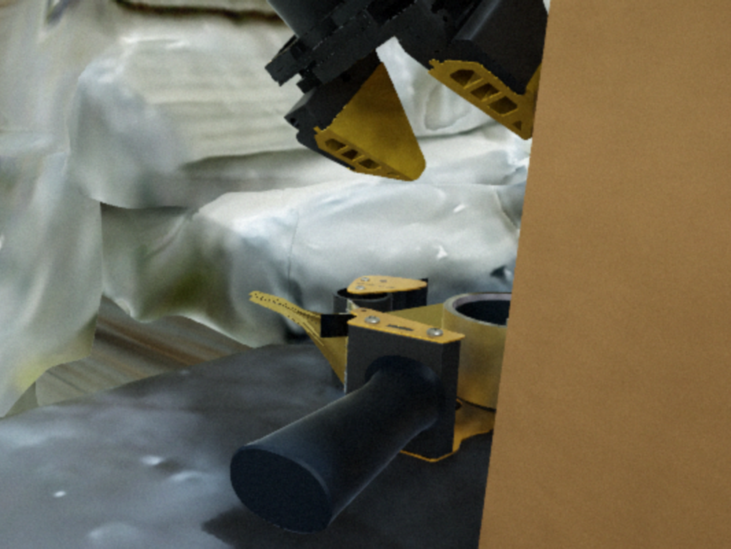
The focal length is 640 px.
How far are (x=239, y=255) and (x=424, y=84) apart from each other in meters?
0.284

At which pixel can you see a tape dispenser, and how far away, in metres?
[417, 371], 0.318 metres

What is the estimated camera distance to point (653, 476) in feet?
0.590

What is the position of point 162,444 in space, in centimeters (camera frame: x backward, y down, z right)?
(-33.9, 8.9, -10.7)

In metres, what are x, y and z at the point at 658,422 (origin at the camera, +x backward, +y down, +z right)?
(-0.178, 0.041, 0.081)

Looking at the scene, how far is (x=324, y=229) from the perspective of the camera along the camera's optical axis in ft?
1.744

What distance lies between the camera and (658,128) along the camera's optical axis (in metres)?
0.174

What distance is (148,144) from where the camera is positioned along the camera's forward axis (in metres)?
0.478

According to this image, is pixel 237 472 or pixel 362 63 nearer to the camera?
pixel 237 472

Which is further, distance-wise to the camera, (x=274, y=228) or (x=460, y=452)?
(x=274, y=228)

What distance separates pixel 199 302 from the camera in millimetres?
528

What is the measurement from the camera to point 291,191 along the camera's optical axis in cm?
56.3

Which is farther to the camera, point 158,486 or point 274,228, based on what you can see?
point 274,228

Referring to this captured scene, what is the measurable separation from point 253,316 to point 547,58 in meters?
0.344

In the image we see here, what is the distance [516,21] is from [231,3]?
0.331m

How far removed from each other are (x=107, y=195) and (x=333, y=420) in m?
0.337

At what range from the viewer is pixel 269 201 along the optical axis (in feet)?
1.737

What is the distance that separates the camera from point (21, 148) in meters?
0.619
